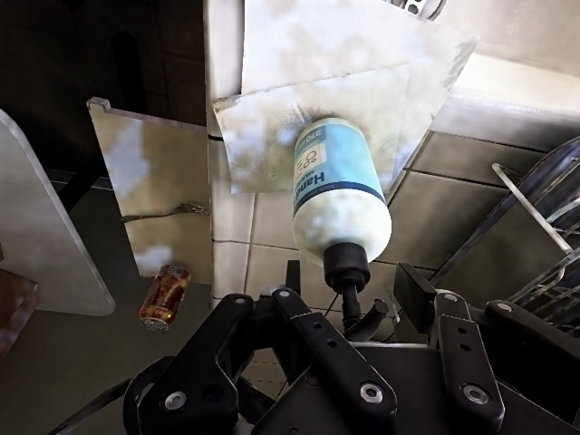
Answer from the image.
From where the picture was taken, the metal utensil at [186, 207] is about 47.2 centimeters away.
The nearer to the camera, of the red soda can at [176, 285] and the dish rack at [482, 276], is the dish rack.
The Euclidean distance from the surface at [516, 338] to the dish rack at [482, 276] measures 17.5 centimeters.
